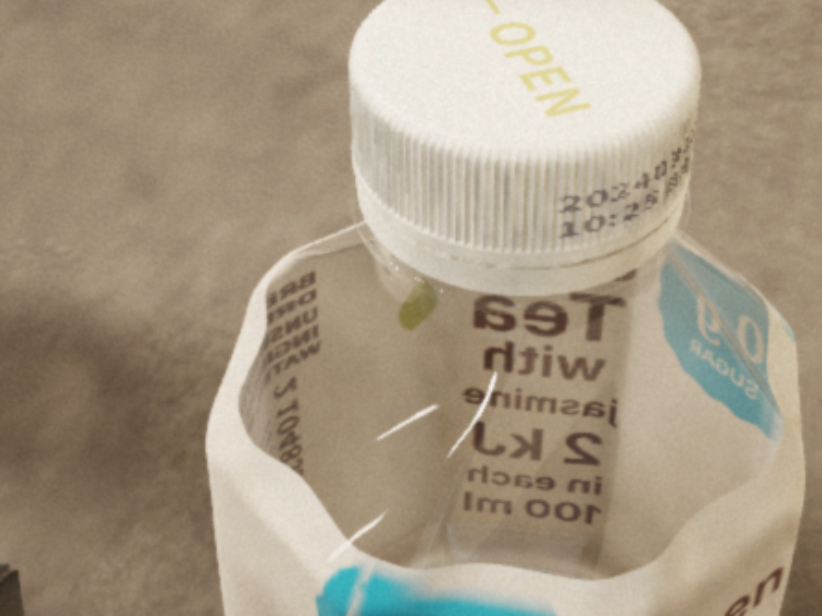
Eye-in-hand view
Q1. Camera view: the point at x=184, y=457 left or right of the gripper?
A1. left

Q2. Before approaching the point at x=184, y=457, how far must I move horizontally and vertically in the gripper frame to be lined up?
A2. left: 3.3 inches; down: 3.8 inches

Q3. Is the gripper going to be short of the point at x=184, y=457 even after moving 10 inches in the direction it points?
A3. no

